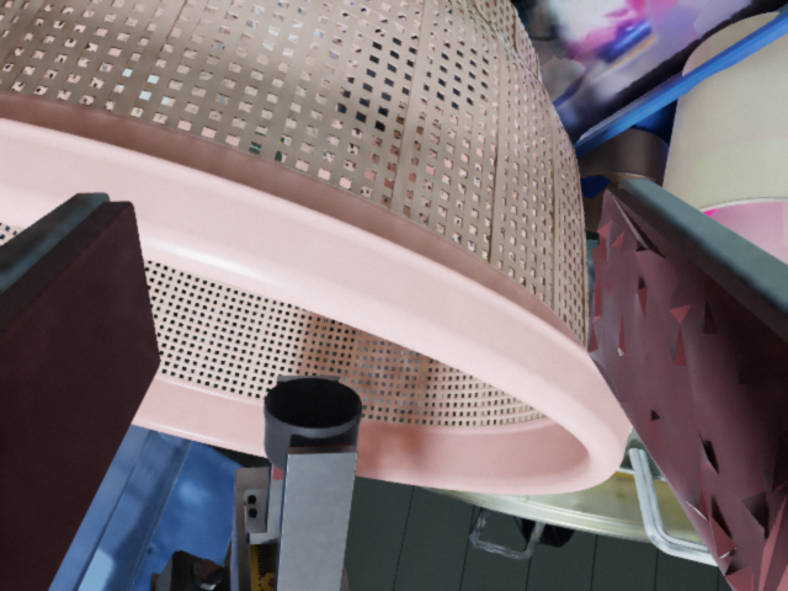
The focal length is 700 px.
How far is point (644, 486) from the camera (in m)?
0.423
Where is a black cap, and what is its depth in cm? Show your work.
Position in the image: (325, 413)
Edges: (264, 433), (361, 400)
Size in pixels = √((361 - 264)² + (433 - 400)²) = 102 px
True size ≈ 3.5 cm
Distance from the camera = focal length × true size / size in pixels = 700 × 3.5 / 102 = 24.0 cm
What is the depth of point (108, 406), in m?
0.069
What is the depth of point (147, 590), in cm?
85.3
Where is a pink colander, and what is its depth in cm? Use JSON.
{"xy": [350, 255], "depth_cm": 16.7}
